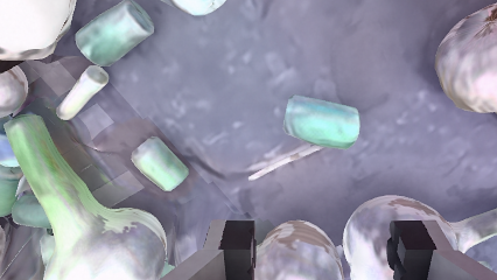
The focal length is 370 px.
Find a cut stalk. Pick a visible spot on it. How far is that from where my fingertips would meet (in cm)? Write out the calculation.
Where the fingertips would meet: pixel (321, 233), depth ≈ 13.2 cm
Cut stalk: pixel (120, 33), depth ≈ 16.3 cm
Ahead = object depth - fingertip depth = 16.3 - 13.2 = 3.1 cm
Right of the fingertips ≈ -8.5 cm
Down from the fingertips ≈ -8.0 cm
Total distance = √(ahead² + right² + down²) = √(3.1² + (-8.5)² + (-8.0)²) = 12.1 cm
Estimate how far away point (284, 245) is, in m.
0.18
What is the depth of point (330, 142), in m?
0.18
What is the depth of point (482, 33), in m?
0.15
